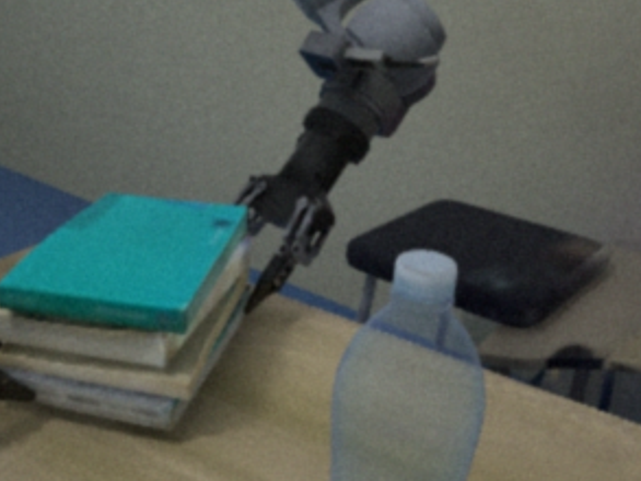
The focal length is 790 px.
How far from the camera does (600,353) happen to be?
1270 millimetres

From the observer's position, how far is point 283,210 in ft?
2.368

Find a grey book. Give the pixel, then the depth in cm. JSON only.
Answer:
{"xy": [127, 407], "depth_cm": 54.2}

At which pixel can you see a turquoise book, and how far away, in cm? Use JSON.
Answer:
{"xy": [158, 250], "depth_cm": 59.7}

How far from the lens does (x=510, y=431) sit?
0.584 metres

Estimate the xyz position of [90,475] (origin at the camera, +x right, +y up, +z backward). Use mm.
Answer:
(-150, -154, -513)

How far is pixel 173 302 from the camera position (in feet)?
1.706

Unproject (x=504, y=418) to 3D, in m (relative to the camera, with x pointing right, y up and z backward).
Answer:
(0.142, -0.138, -0.599)

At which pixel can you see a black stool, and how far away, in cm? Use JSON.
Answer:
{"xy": [513, 261], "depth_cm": 145.2}

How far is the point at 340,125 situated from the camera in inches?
28.57

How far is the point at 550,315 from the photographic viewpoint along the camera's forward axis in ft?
4.509

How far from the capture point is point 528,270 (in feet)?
4.664

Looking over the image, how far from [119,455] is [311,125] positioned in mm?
352

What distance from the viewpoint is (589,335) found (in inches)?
51.75

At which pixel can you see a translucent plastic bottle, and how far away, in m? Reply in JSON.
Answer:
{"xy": [421, 372], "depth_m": 0.334}

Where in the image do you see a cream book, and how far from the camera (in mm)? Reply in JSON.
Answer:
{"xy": [38, 361], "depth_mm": 551}

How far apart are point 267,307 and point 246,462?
222 millimetres
